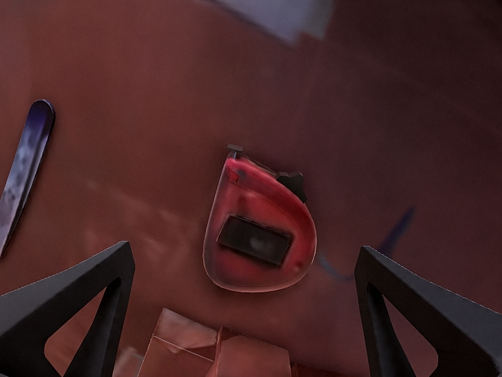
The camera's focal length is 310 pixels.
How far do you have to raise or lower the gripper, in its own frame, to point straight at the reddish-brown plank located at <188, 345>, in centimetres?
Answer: Down: 9 cm
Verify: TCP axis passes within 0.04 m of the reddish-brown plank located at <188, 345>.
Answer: No
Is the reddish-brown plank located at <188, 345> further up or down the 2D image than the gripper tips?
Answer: Down
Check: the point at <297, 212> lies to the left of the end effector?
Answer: No
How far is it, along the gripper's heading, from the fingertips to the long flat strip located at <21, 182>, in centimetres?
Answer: About 6 cm
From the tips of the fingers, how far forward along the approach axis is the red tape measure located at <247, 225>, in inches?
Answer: About 1 in
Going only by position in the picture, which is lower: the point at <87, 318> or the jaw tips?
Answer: The point at <87, 318>
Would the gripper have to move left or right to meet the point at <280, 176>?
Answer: Right
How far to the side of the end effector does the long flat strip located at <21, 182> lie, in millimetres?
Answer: Left: 148 mm
